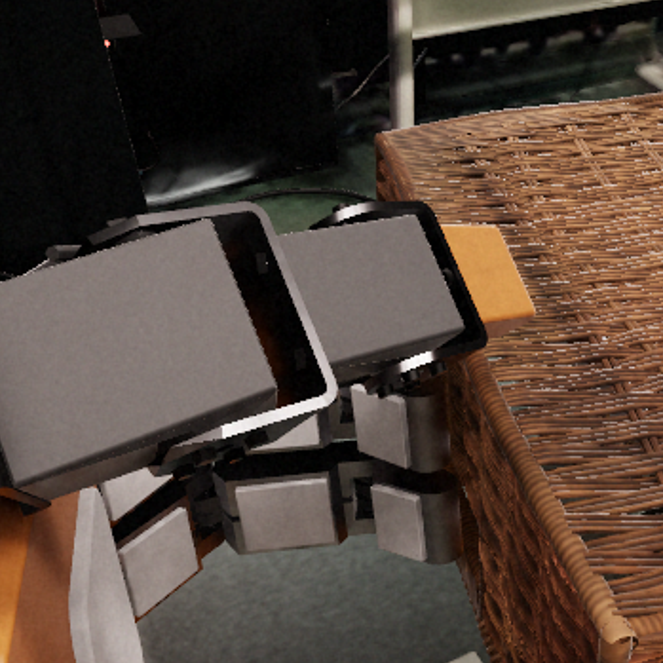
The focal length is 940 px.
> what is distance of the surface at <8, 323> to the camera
About 16.2 centimeters.
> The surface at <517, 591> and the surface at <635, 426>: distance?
About 6.2 centimeters.
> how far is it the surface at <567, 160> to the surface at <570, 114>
About 3.6 centimeters.
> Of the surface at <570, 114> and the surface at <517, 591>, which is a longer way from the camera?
The surface at <570, 114>.
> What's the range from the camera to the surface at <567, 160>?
About 36.9 centimeters.
